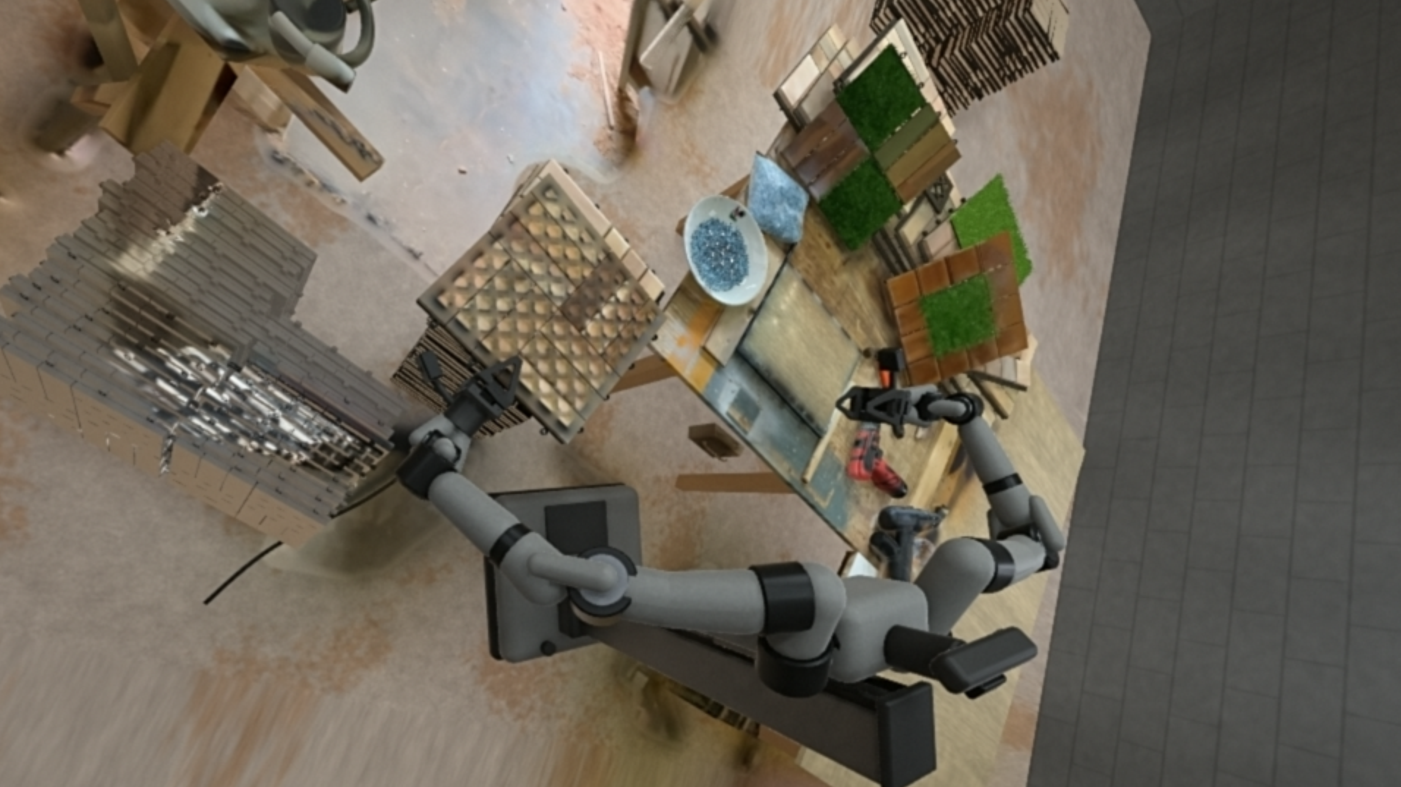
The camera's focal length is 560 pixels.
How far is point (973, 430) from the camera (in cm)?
107.2
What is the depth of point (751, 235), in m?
1.22
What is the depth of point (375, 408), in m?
1.21
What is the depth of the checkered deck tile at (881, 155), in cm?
131.0
